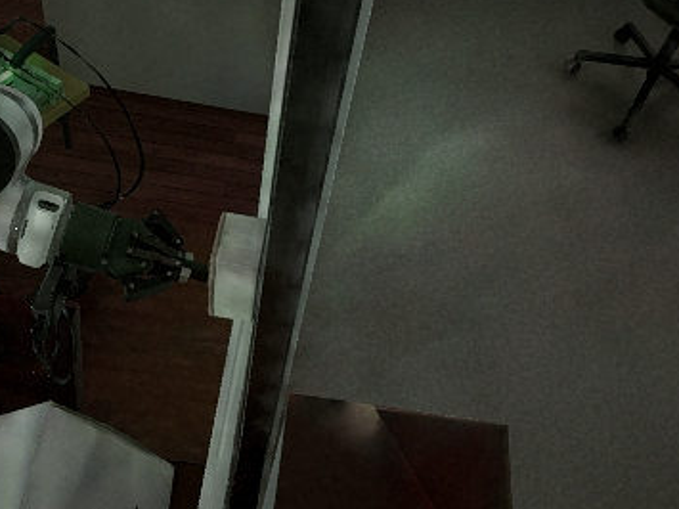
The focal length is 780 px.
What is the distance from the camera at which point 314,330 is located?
2171 millimetres

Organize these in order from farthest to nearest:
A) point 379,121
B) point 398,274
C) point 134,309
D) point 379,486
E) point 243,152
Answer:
point 379,121 → point 243,152 → point 398,274 → point 134,309 → point 379,486

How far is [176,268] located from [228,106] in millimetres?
1776

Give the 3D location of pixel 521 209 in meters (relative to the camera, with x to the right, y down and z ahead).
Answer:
(0.596, -0.148, 2.561)

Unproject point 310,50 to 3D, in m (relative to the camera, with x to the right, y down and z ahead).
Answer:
(-0.036, -0.253, 0.967)

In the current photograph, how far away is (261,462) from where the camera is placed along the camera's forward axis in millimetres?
1933

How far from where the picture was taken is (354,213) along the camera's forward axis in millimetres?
2441

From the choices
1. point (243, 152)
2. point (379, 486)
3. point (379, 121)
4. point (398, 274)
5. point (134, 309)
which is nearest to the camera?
point (379, 486)

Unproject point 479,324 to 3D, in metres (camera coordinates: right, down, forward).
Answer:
(0.405, 0.202, 2.268)

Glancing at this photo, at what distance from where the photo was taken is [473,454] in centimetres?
130.1

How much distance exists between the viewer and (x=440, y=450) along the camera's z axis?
1.295 m

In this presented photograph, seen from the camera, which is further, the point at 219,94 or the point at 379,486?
the point at 219,94

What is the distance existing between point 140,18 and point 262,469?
1.386 meters

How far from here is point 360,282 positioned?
7.514ft

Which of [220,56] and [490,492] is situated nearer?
[490,492]

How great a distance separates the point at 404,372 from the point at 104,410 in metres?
0.789

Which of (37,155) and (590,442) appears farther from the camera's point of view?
(37,155)

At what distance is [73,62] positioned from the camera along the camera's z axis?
2.525 meters

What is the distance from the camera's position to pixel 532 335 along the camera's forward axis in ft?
7.460

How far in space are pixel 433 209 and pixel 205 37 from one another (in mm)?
890

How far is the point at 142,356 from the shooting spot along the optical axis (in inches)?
80.68

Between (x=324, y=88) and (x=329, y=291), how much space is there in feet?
4.202

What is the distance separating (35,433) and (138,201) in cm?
147.3
